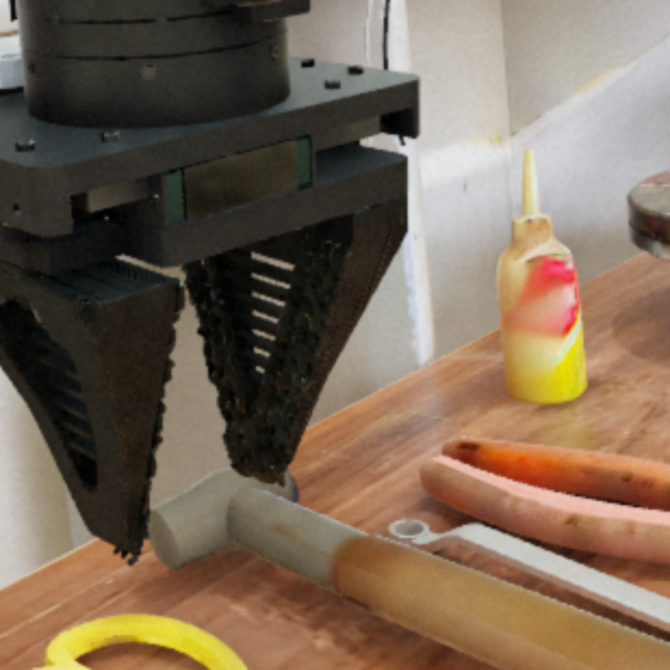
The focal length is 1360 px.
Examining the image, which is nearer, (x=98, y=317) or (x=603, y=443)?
(x=98, y=317)

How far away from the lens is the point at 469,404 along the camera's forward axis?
0.66 metres

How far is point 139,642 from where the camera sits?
462mm

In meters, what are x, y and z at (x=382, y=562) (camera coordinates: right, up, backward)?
(0.015, -0.073, -0.444)

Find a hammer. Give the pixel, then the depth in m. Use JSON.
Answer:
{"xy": [272, 525], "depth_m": 0.478}

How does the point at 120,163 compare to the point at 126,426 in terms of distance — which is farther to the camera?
the point at 126,426

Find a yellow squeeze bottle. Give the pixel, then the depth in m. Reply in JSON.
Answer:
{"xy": [551, 361], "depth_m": 0.641}

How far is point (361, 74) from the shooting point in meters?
0.31

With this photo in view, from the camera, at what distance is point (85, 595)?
0.50 meters

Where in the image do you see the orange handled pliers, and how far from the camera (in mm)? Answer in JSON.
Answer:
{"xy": [508, 497], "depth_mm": 513}

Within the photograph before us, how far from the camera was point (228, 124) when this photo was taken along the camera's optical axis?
26.5 cm

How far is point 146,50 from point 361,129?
0.188ft

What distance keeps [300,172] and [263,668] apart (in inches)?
8.37

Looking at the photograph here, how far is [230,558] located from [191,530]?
37mm

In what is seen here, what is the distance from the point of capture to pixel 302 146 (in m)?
0.28

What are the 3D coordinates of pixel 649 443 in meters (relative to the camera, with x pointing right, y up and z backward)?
(0.132, -0.045, -0.593)

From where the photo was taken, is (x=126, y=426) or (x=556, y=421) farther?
(x=556, y=421)

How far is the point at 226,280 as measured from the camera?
334mm

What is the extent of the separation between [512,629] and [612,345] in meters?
0.34

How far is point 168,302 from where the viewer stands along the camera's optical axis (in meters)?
0.26
